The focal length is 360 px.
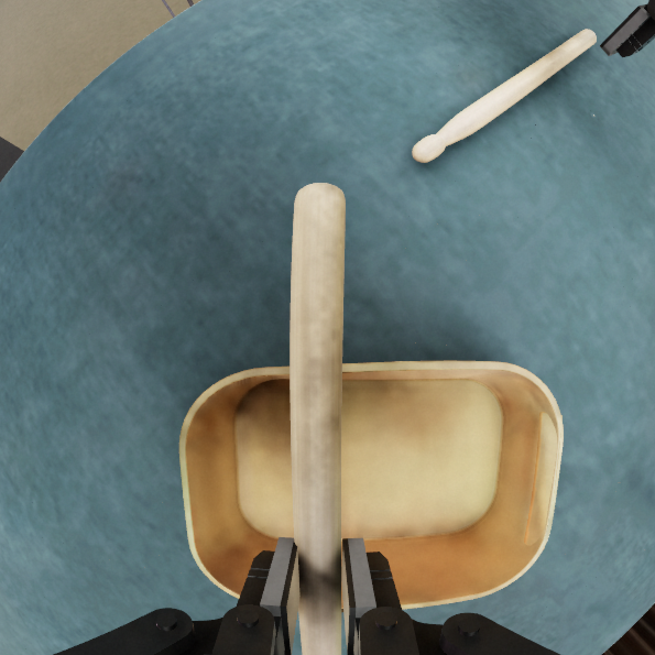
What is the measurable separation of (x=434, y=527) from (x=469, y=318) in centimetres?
12.0

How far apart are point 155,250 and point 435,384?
17.1 centimetres

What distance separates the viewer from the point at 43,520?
18.8 centimetres

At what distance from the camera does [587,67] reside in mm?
188

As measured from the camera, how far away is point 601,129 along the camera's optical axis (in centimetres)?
18.8

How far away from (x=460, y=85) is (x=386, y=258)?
133 millimetres

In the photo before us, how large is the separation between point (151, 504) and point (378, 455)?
142 millimetres

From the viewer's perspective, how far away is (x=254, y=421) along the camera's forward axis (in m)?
0.181

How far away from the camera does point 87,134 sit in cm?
19.0

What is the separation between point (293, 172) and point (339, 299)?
121 millimetres

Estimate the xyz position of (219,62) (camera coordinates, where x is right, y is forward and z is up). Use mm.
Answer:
(-73, 190, 177)

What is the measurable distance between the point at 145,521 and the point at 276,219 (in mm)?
201

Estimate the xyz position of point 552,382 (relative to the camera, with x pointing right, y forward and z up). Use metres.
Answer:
(0.134, 0.186, -0.033)

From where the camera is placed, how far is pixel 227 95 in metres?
0.189

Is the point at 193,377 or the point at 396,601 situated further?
the point at 193,377

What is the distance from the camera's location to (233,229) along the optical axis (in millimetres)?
188

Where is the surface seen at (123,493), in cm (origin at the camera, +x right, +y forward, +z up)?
(-12.8, 18.7, -10.5)

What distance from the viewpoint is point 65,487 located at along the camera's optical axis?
0.616 feet

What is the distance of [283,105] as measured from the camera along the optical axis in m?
0.189

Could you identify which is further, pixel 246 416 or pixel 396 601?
pixel 246 416
